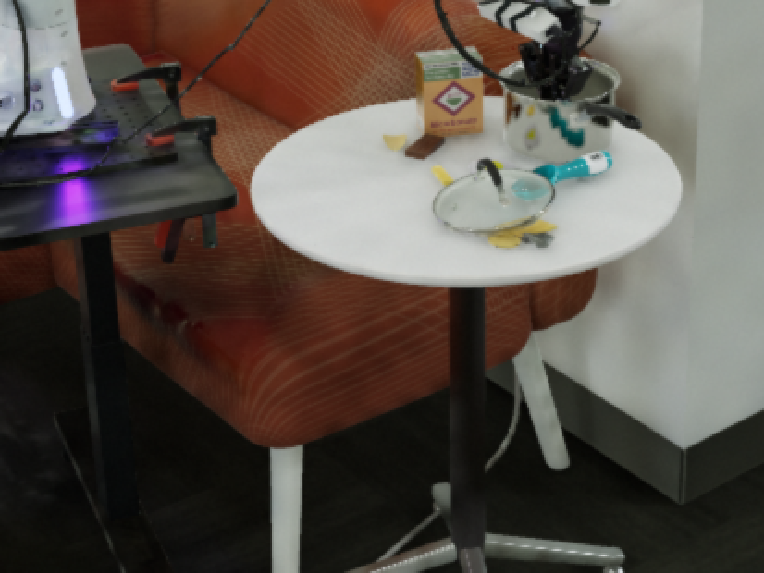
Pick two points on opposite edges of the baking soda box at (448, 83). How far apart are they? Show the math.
Real size ≈ 12.8 cm
Edges: (448, 50), (450, 136)
Apparent size = √((450 - 448)² + (136 - 50)²) = 86 px
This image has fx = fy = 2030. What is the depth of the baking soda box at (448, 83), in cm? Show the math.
Depth = focal length × real size / apparent size = 2030 × 12.8 / 86 = 302.1 cm
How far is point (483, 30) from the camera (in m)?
3.235
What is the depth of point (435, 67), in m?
2.949
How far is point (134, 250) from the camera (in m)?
3.278
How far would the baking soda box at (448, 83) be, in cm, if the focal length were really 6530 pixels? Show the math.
Depth = focal length × real size / apparent size = 6530 × 12.8 / 86 = 971.9 cm
